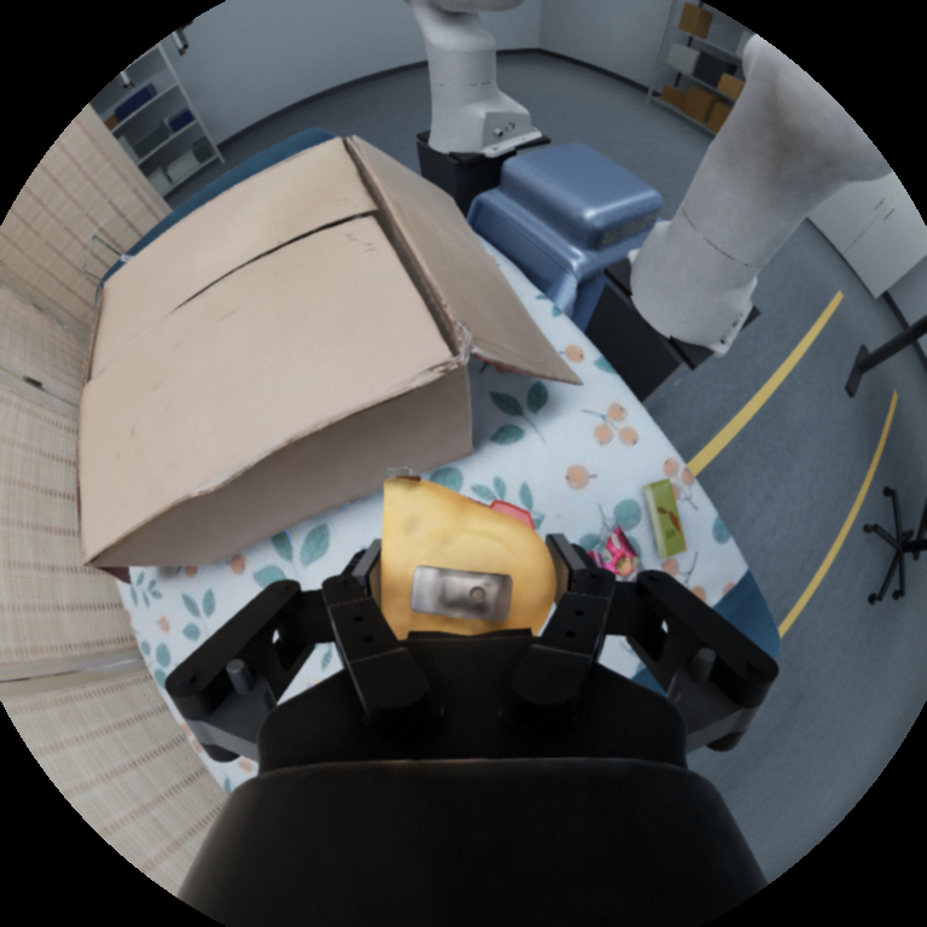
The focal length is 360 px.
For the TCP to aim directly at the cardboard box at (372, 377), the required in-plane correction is 1.9 inches to the left and 3.1 inches up.
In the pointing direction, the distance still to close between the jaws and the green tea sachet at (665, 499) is 6.7 inches.
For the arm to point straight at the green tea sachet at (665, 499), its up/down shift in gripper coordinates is 1.0 inches down.
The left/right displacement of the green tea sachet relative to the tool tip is 7.8 inches to the right.
